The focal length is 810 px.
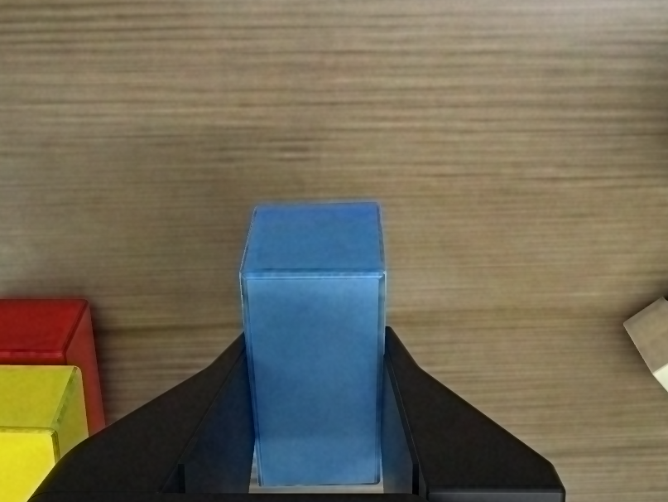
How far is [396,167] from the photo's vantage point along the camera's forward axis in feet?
0.79

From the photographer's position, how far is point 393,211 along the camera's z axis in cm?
24.6

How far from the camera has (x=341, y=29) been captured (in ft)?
0.72

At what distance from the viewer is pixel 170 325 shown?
0.27 metres

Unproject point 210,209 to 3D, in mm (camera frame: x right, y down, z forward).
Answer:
(-37, -13, 245)

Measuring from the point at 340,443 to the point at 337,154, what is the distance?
0.09 metres

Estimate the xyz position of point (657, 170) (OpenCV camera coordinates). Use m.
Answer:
(0.097, -0.024, 0.240)

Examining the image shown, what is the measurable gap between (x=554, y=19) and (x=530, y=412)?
0.14 meters

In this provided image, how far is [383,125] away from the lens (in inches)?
9.18

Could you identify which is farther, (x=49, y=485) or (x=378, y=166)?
(x=378, y=166)

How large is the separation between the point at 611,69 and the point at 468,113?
0.04 meters

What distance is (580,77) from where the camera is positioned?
227mm

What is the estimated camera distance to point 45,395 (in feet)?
0.73

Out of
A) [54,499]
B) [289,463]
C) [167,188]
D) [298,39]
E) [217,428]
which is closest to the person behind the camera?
[54,499]

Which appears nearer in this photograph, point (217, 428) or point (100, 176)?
point (217, 428)

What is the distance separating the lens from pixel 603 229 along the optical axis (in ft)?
0.82

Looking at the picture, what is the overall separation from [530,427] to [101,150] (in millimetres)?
172
